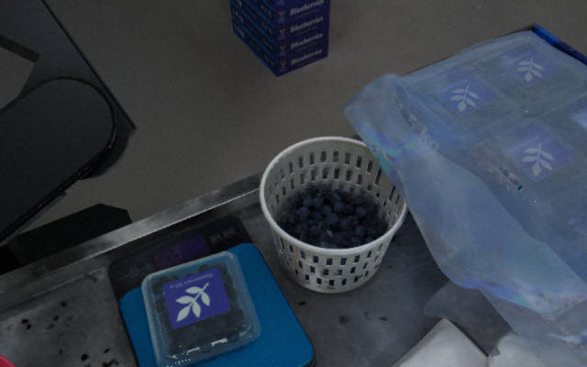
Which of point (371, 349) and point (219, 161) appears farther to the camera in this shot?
point (219, 161)

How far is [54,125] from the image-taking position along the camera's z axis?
18.09 inches

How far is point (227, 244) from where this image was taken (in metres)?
0.712

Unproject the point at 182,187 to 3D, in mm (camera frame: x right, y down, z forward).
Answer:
(-396, 15, 1912)

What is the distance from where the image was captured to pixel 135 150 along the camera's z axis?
6.670ft

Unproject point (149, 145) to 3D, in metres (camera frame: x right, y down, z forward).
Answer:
(-0.555, -0.146, 2.048)

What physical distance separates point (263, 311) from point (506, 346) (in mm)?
281

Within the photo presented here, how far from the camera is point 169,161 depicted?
78.43 inches

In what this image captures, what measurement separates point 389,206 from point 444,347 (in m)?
0.184

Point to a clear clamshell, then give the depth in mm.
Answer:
(204, 290), 605 mm

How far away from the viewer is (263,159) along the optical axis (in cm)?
199.7

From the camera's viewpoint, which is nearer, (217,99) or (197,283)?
(197,283)

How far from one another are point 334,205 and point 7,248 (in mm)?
683

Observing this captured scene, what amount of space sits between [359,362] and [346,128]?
1.531 meters

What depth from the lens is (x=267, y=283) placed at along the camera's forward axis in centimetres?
65.0

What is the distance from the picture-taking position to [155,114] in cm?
216.0

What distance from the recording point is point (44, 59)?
0.475 m

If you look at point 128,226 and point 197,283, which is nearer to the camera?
point 197,283

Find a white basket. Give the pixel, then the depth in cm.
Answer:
(356, 146), 69.2 cm
